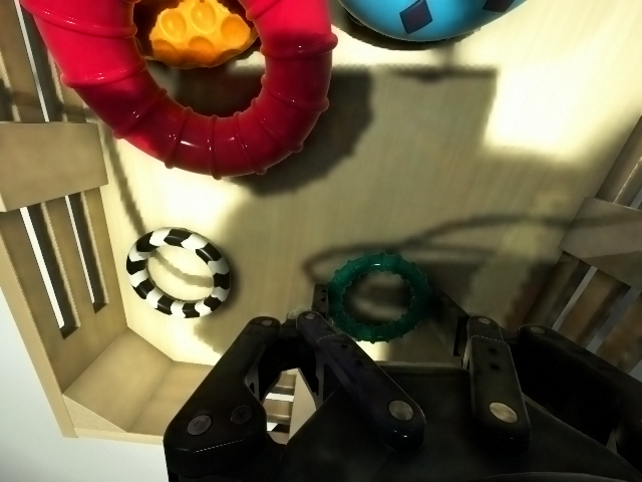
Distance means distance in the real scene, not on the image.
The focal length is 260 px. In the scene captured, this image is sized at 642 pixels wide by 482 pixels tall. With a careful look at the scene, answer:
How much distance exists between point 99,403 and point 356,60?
22.2cm

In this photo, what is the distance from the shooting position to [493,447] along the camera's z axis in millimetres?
63

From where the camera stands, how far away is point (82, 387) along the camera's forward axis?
145 mm

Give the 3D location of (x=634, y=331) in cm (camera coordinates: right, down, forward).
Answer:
(13.7, 4.0, 11.5)

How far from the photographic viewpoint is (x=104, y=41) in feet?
0.264

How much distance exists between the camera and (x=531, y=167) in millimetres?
133

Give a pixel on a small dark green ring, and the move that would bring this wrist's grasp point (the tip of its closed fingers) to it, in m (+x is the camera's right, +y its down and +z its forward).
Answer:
(402, 268), offset (0.011, -0.020, -0.023)

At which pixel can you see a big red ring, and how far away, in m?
(285, 98), 0.094 m

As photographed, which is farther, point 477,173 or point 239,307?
point 239,307

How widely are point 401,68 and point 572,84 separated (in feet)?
0.254

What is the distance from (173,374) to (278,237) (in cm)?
12.8

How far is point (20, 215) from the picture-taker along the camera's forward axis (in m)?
0.106

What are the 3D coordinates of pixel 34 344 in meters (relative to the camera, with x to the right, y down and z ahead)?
(-0.133, 0.048, 0.122)

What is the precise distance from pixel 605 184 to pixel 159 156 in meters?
0.212

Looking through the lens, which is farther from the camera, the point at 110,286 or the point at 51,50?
the point at 110,286

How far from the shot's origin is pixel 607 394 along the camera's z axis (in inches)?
3.20

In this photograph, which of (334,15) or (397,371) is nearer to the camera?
(397,371)

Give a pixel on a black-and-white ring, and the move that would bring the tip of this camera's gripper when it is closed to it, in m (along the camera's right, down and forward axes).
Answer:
[138,263], offset (-0.139, -0.022, -0.016)

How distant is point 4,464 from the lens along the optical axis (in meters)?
0.262

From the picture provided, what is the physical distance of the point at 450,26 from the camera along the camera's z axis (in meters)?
0.094
